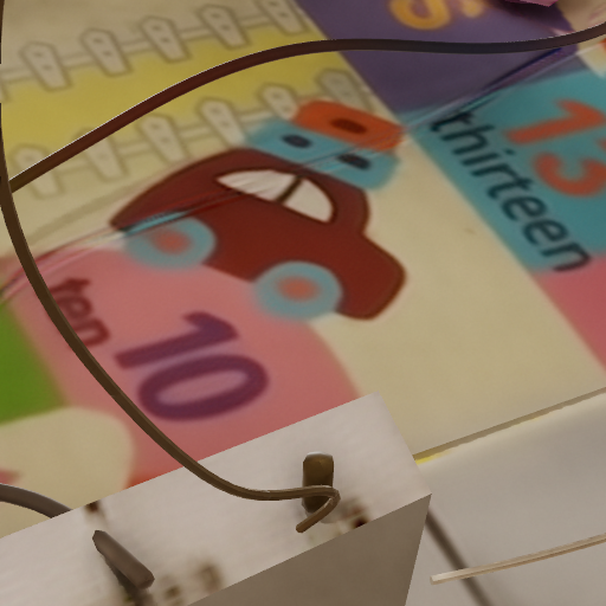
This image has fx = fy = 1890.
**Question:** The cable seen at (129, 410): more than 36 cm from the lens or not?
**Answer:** Yep

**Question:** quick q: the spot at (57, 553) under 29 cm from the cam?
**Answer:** Nope

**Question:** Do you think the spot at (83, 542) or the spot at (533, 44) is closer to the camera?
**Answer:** The spot at (83, 542)

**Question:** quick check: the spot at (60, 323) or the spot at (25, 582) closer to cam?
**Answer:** The spot at (60, 323)

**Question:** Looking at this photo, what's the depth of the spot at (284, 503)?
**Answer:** 59.6 cm

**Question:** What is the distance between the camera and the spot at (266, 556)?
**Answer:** 58.4 cm

